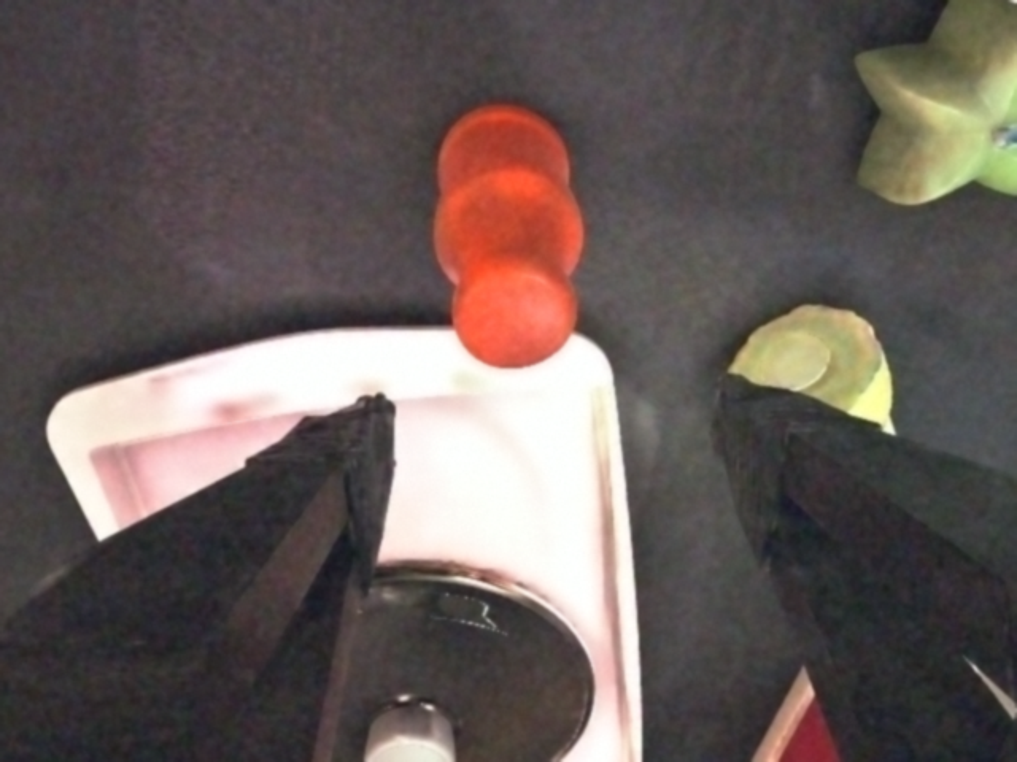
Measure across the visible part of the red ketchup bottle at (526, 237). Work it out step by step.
Real size ≈ 2.9 cm
Edges: (434, 237), (583, 237)
Apparent size = 583 - 434 = 149 px
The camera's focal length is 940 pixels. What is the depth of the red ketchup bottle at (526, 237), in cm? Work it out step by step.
Depth = focal length * real size / apparent size = 940 * 2.9 / 149 = 18.3 cm
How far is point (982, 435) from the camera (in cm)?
27.2
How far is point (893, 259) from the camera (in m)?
0.239
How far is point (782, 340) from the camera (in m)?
0.238
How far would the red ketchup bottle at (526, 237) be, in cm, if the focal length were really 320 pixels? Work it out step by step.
Depth = focal length * real size / apparent size = 320 * 2.9 / 149 = 6.2 cm
